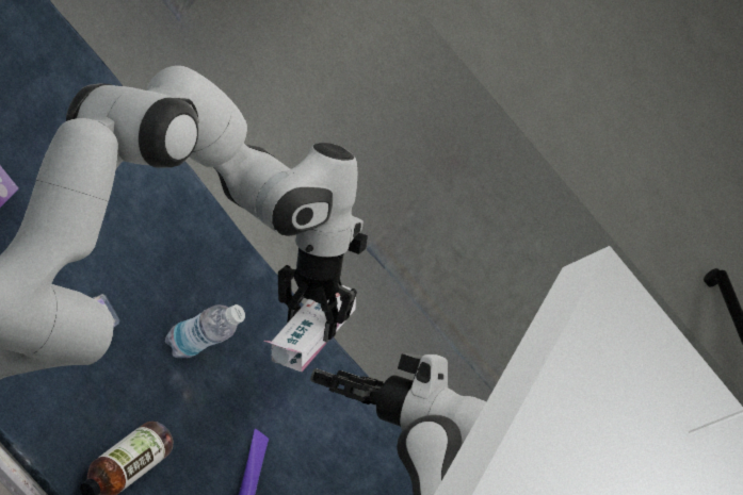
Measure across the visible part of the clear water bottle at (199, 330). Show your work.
Physical size ≈ 5.5 cm
Endpoints: (192, 317), (207, 345)
Size in pixels = √((207 - 192)² + (345 - 317)²) = 32 px
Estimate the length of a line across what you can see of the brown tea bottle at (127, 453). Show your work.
Physical size ≈ 6.7 cm
Endpoints: (118, 441), (143, 474)
Size in pixels = √((143 - 118)² + (474 - 441)²) = 41 px
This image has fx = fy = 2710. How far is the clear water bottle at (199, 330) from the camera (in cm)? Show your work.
Depth = focal length · physical size / size in pixels = 2710 · 5.5 / 32 = 465.8 cm
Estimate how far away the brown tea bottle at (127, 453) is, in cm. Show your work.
Depth = focal length · physical size / size in pixels = 2710 · 6.7 / 41 = 442.9 cm
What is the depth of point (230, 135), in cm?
413.6
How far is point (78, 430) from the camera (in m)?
4.413
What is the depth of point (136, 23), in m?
5.920
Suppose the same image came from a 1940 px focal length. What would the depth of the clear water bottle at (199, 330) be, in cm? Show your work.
Depth = focal length · physical size / size in pixels = 1940 · 5.5 / 32 = 333.4 cm
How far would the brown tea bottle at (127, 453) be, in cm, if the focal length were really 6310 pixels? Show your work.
Depth = focal length · physical size / size in pixels = 6310 · 6.7 / 41 = 1031.1 cm
